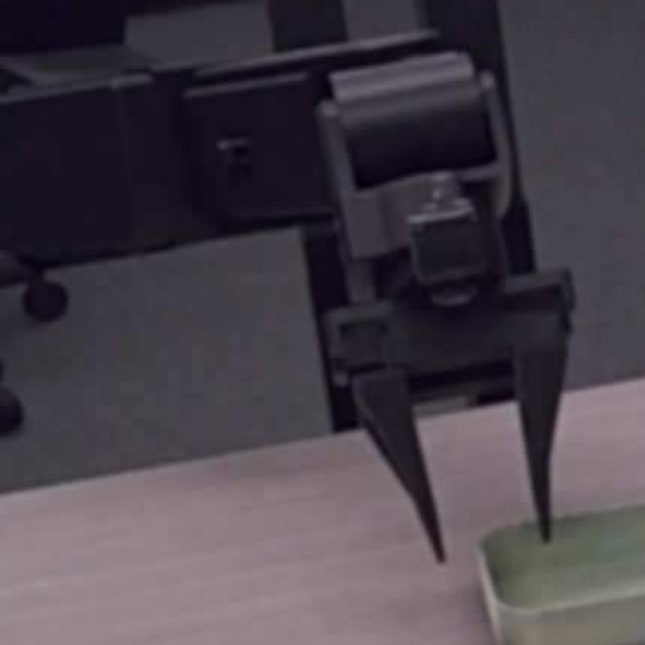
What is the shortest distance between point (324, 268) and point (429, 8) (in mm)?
177

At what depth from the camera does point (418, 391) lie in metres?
1.072

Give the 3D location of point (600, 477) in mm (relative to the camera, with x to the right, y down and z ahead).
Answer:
(127, 71, 1175)

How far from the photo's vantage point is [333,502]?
1194mm

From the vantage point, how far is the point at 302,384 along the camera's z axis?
3.010 m

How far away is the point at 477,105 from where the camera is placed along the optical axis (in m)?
1.061

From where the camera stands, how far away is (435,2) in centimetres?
157.3

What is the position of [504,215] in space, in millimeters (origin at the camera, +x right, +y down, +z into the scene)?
(114, -67, 1621)

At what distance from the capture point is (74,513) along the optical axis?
1.228 meters

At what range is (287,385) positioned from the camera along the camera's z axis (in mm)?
3013

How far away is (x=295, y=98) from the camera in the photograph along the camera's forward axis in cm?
115.8

